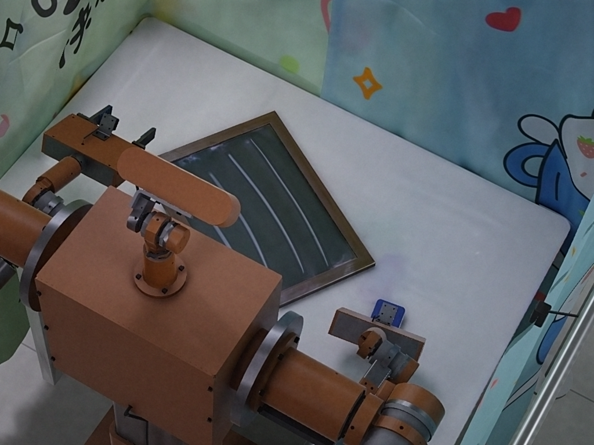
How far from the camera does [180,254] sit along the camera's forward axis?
160.6 cm

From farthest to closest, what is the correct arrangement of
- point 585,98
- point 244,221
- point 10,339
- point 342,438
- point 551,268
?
point 10,339 > point 551,268 > point 244,221 > point 585,98 > point 342,438

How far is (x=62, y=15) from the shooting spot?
7.091ft

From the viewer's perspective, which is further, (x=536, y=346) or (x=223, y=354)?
(x=536, y=346)

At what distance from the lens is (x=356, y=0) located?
2.287 meters

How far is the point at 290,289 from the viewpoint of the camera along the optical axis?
7.458 feet

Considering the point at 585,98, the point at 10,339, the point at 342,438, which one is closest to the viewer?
the point at 342,438

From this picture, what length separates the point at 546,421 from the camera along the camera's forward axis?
299.6cm

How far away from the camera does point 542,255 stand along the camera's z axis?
2.367m

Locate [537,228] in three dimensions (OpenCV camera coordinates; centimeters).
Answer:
(46.8, 1.2, 240.1)

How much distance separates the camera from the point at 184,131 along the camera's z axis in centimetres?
247.1

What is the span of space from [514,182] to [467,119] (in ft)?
0.594

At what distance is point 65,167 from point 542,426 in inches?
56.61

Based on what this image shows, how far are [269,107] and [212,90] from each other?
123 mm

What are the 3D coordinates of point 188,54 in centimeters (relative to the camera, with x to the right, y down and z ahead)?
(-22.6, -35.3, 258.1)

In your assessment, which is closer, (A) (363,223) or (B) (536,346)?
(B) (536,346)

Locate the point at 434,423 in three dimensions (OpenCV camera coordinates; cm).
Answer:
(17.7, 25.8, 158.3)

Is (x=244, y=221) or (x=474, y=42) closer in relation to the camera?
(x=474, y=42)

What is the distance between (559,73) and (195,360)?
97.0 centimetres

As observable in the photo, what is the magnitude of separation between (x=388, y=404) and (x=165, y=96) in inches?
43.97

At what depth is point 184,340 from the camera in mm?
1539

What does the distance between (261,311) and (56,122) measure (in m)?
1.027

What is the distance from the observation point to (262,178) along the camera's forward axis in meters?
2.410
